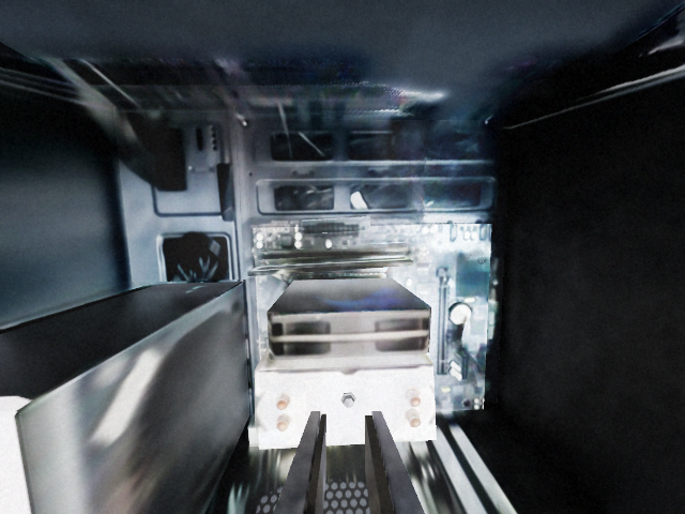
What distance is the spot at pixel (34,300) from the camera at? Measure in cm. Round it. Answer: 14 centimeters.
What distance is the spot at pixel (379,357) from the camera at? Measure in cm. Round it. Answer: 12 centimeters.
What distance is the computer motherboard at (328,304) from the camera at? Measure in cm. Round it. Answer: 13 centimeters.
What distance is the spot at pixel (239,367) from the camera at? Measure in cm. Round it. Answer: 22 centimeters.
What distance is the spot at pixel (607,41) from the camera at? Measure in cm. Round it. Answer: 13 centimeters.
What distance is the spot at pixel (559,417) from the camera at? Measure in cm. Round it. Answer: 19 centimeters.
